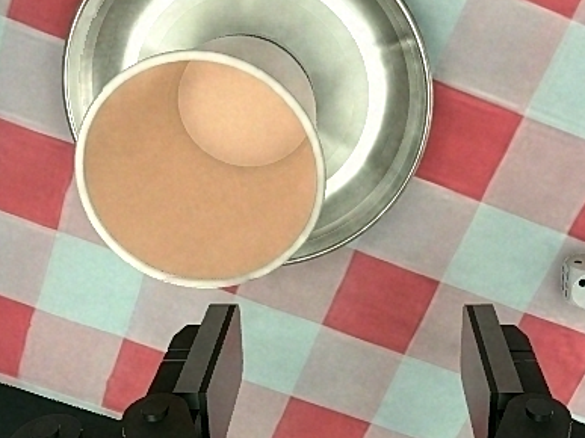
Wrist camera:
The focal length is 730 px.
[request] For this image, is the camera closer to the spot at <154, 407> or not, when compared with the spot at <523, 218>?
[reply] yes
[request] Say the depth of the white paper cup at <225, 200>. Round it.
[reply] 0.27 metres
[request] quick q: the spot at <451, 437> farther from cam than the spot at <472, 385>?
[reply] yes
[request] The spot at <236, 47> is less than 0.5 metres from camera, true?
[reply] yes
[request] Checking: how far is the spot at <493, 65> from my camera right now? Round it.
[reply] 0.27 metres
